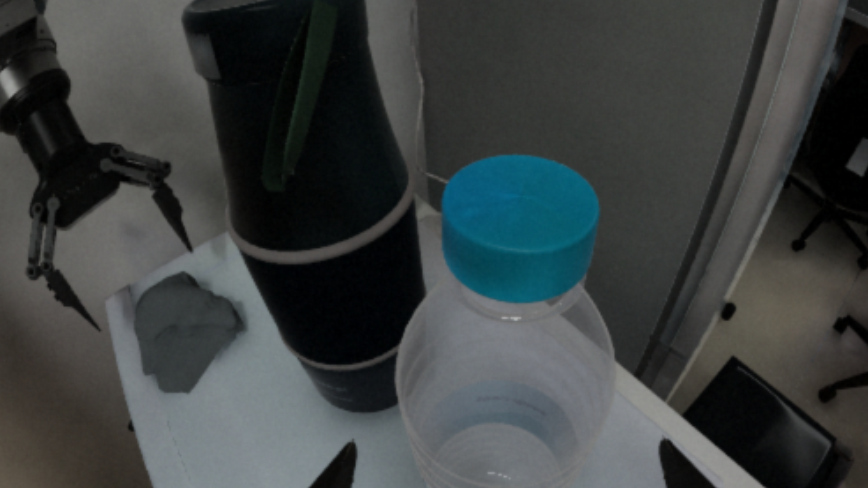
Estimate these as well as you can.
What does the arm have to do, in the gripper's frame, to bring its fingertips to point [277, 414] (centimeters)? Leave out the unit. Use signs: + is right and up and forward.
(-15.0, -10.8, 12.0)
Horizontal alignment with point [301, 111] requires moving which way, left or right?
left
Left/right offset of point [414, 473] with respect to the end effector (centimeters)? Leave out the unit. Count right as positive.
-5.1
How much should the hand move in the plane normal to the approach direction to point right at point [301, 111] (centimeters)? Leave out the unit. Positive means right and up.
(-6.3, 9.5)
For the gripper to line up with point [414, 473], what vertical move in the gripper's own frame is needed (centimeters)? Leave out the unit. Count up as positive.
-12.1
